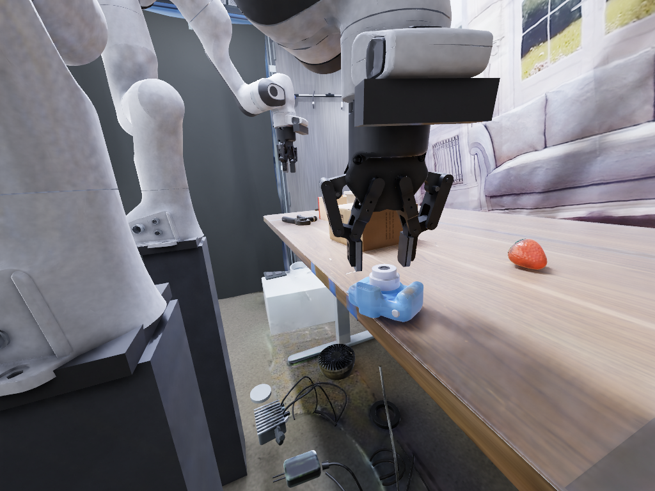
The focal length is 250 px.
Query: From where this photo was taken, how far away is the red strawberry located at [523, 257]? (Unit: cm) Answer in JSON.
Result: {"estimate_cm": 37}
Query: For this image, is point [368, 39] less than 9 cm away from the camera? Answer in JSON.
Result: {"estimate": false}
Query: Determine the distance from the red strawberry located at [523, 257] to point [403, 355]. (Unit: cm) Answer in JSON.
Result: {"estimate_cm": 27}
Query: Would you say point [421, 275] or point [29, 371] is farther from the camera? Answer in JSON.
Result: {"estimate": "point [421, 275]"}
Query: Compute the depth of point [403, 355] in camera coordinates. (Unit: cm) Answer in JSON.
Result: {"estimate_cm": 23}
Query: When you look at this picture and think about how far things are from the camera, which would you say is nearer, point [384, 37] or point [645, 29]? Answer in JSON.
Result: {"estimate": "point [384, 37]"}
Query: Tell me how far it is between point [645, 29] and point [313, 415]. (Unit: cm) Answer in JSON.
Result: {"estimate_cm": 154}
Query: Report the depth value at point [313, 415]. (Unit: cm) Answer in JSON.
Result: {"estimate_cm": 112}
